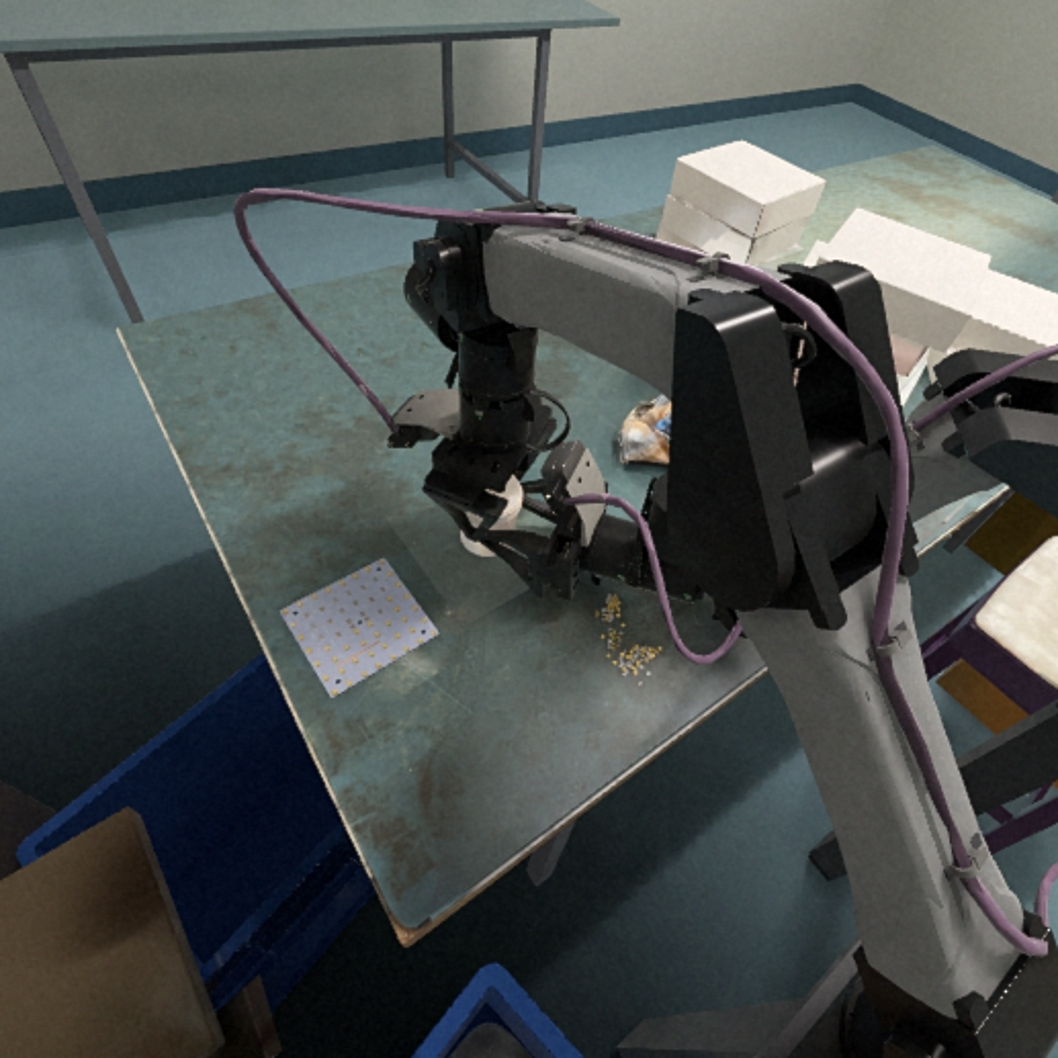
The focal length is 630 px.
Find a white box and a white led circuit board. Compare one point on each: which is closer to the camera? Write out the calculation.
White box: at (676, 215), depth ≈ 98.8 cm
White led circuit board: at (334, 627), depth ≈ 55.4 cm
Compare the depths: 55.4 < 98.8
Closer: white led circuit board
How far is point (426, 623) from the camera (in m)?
0.569
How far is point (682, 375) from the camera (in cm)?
24.2
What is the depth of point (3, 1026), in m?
0.580
